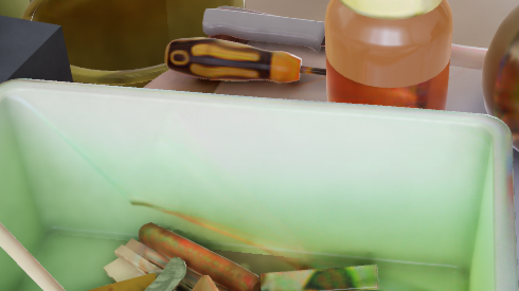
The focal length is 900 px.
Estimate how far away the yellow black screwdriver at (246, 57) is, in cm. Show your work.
Real span ≈ 2.8 cm
Opposite edges: (243, 80), (248, 45)
Apparent span = sqrt((248 - 243)^2 + (80 - 45)^2) = 35 px
Distance from the camera = focal length * real span / apparent span = 900 * 2.8 / 35 = 72.0 cm
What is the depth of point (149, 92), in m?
0.535
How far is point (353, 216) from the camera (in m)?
0.553
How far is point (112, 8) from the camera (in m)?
1.318
